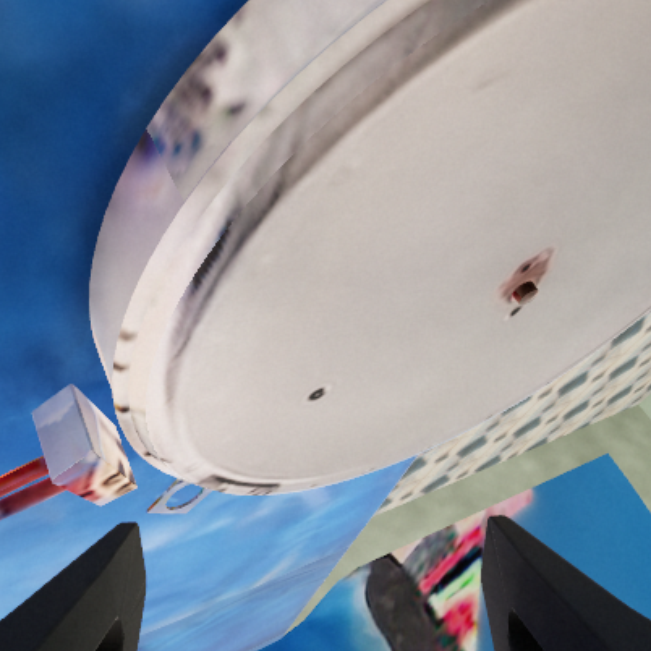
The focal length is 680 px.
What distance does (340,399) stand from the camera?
0.556 feet

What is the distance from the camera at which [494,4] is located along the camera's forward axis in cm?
9.1

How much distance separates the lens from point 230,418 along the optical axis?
149 millimetres

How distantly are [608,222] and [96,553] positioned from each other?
0.130 meters

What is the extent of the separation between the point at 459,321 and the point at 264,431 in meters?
0.054

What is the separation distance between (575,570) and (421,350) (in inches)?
3.33

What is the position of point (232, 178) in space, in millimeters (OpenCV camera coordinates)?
(-14, -22, 100)

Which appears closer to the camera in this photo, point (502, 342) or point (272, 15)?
point (272, 15)

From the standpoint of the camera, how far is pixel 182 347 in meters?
0.119

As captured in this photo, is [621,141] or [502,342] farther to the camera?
[502,342]

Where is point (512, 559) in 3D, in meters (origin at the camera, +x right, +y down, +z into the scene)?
(0.027, 0.034, 0.098)

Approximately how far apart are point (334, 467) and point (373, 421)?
26mm

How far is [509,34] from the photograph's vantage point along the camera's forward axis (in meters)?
0.094

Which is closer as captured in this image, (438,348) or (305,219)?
(305,219)

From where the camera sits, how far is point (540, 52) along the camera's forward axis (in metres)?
0.100

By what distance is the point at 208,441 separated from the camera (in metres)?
0.153

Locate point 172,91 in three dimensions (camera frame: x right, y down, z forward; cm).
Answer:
(-2.5, -3.8, 10.9)

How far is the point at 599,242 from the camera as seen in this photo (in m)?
0.166

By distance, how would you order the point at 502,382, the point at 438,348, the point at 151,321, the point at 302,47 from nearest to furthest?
1. the point at 302,47
2. the point at 151,321
3. the point at 438,348
4. the point at 502,382

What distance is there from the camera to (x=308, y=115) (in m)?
0.095

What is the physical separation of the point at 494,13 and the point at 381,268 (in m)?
0.050

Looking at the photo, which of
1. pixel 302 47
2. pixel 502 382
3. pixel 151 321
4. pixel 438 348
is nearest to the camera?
pixel 302 47

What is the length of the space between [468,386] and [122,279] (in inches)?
4.82
